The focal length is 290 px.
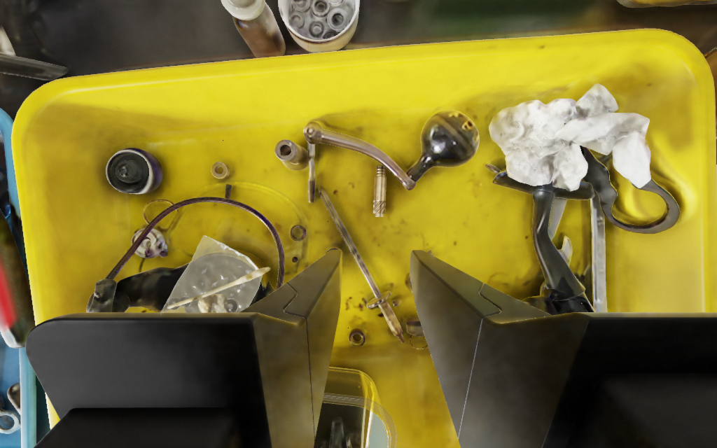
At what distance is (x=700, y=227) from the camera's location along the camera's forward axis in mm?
153

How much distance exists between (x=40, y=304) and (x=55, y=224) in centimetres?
4.4

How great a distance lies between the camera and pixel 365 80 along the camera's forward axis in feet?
0.523

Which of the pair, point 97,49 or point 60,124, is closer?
point 60,124

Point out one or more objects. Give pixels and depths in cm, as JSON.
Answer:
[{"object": "handle sleeve", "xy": [288, 149], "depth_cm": 17.3}, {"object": "metal cylindrical shaft", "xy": [380, 204], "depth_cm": 18.6}, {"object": "crumpled white tissue", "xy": [529, 160], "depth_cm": 16.7}, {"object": "reel handle", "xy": [451, 148], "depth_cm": 16.0}]

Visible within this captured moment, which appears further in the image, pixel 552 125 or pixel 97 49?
pixel 97 49

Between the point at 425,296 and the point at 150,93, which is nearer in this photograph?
the point at 425,296

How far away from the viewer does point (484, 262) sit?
196 mm

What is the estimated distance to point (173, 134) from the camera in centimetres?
19.0

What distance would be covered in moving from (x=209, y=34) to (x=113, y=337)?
0.722ft

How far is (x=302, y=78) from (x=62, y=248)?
16.6cm

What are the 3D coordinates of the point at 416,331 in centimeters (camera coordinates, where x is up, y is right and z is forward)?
(-7.1, 3.9, 19.1)

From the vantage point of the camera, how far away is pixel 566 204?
194mm

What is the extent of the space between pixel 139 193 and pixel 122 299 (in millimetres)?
71

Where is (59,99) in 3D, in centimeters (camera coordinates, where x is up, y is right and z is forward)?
(6.5, -15.7, 15.2)

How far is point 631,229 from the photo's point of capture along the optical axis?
0.576 ft

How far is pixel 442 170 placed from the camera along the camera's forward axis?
0.633 ft

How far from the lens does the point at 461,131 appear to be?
0.157 m
